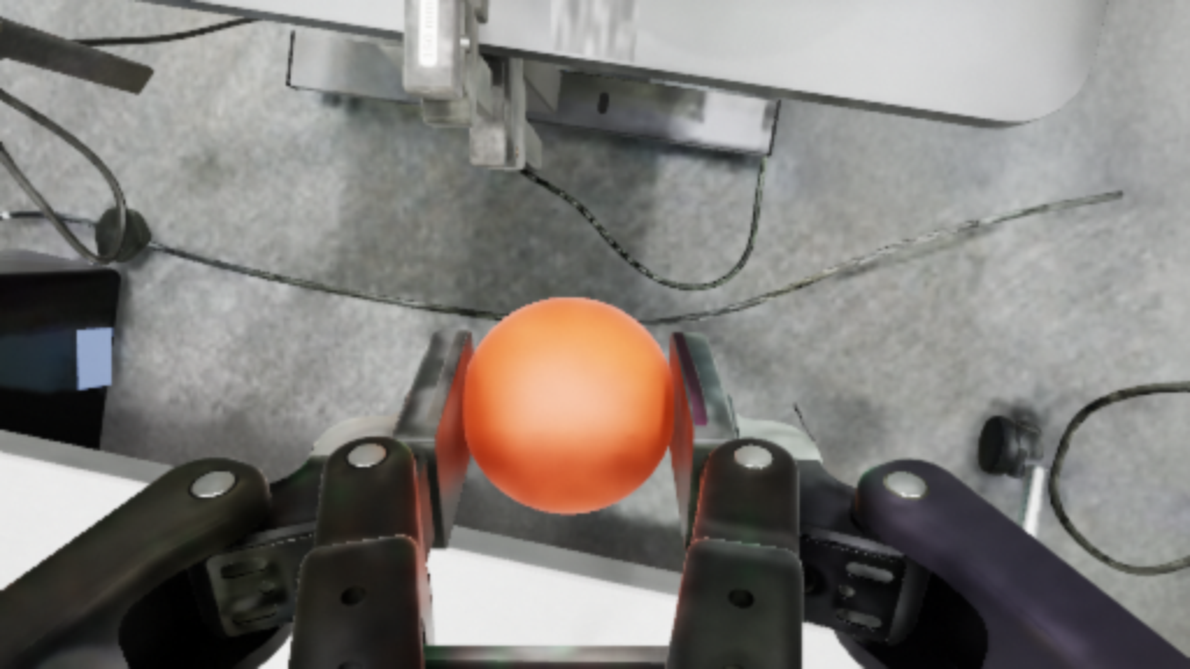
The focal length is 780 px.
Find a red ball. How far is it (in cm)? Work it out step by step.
Location: (561, 426)
Edges: (568, 297), (568, 513)
Apparent span = 513 - 297 = 216 px
Physical span ≈ 3.8 cm
Depth = focal length * physical span / apparent span = 780 * 3.8 / 216 = 13.7 cm
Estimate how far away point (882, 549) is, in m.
0.10
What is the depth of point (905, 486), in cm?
9.8
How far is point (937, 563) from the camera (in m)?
0.09
